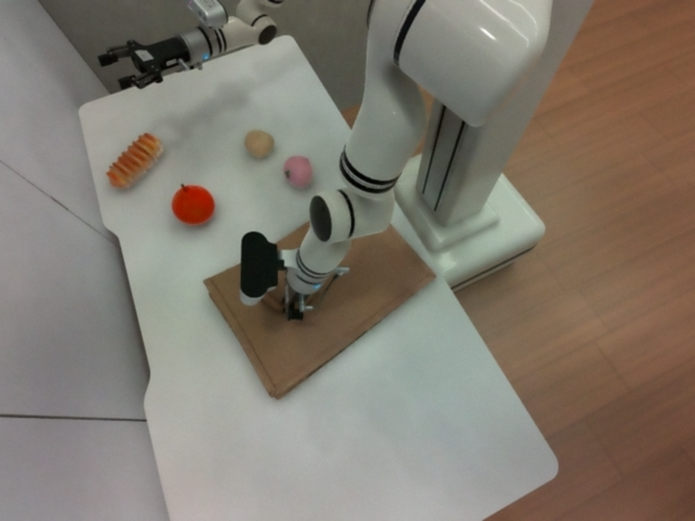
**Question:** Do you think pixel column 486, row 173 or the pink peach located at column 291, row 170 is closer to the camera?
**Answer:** the pink peach located at column 291, row 170

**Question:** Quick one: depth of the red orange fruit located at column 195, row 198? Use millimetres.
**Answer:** 763 millimeters

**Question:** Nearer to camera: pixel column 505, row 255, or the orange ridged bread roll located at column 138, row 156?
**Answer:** the orange ridged bread roll located at column 138, row 156

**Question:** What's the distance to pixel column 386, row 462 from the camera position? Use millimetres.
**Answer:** 618 millimeters

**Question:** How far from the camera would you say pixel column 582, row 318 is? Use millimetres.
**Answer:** 1441 millimeters

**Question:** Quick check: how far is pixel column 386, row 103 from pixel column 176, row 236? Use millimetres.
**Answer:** 664 millimeters

